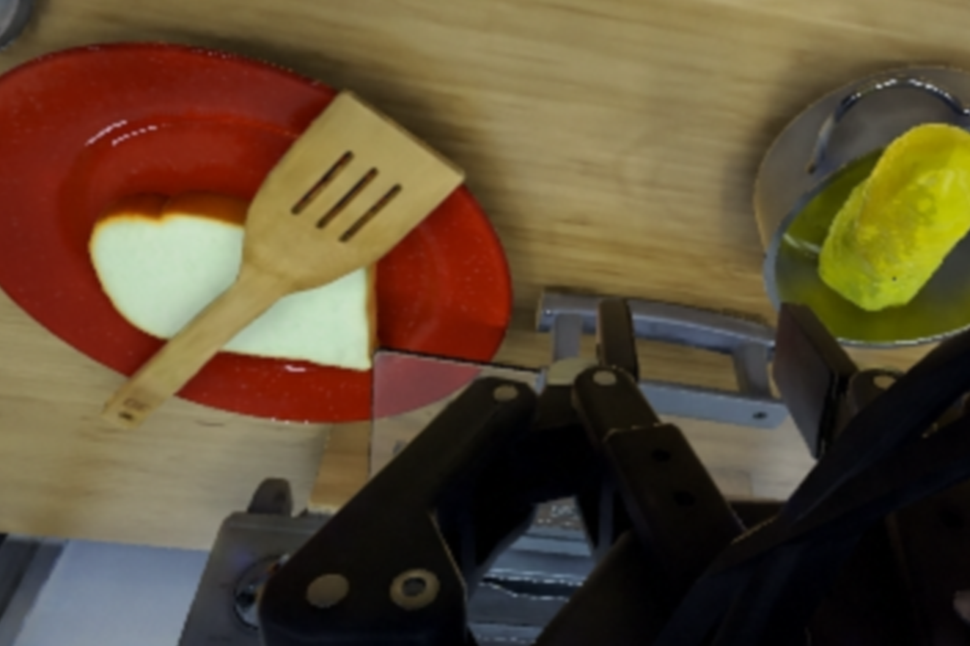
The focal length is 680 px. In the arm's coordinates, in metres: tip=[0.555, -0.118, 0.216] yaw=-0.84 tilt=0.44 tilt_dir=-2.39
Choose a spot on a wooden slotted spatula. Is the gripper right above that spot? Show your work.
Wooden slotted spatula: pixel (292, 257)
Spot straight below the gripper: (659, 60)
Gap right in the picture: about -0.160 m
Gap up in the picture: about -0.086 m
Picture right, in the arm's axes = (cos(yaw), sin(yaw)) = (cos(-0.84), sin(-0.84)) = (0.667, -0.745)
Picture up, in the arm's axes = (-sin(yaw), cos(yaw)) = (0.745, 0.667)
Move = gap right * picture right + gap up * picture up = -0.160 * (0.667, -0.745) + (-0.086) * (0.745, 0.667) = (-0.171, 0.062) m
Goal = tip + move = (0.555, -0.118) + (-0.171, 0.062) = (0.384, -0.056) m
Length of the move = sqrt((-0.171)^2 + 0.062^2) = 0.182 m
Lined up (within 0.02 m)? 0.182 >= 0.02, so no
